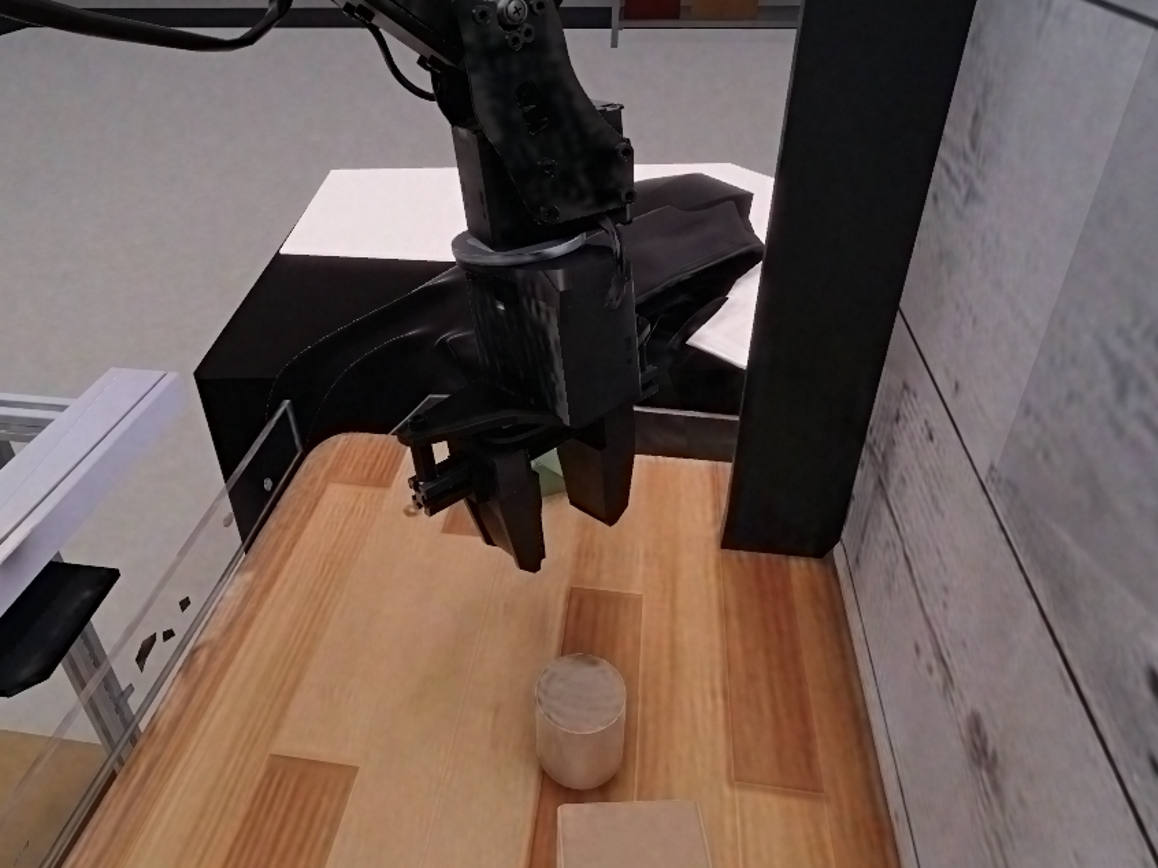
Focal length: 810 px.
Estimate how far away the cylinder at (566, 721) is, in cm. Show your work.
Physical span ~ 2.7 cm
Opposite edges: (536, 721), (624, 721)
Span in the image = 624 - 536 = 88 px
Depth = focal length * physical span / span in the image = 810 * 2.7 / 88 = 24.9 cm
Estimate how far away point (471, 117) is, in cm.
24.6
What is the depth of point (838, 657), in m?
0.298
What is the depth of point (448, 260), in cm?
70.9
